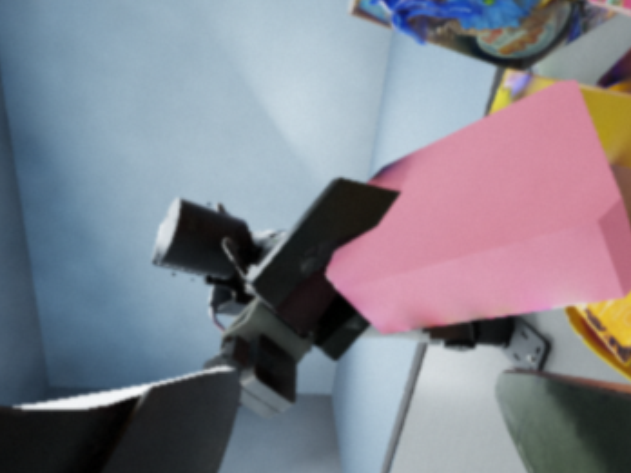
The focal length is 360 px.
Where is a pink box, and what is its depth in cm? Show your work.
Pixel: (488, 216)
Edge pixels: (335, 287), (614, 180)
Size in pixels = √((614 − 335)² + (287 − 180)²) = 299 px
Actual size ≈ 12.9 cm
Distance = focal length × actual size / size in pixels = 360 × 12.9 / 299 = 15.5 cm
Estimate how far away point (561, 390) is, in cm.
8.3
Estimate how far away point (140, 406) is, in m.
0.063
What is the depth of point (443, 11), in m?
0.549
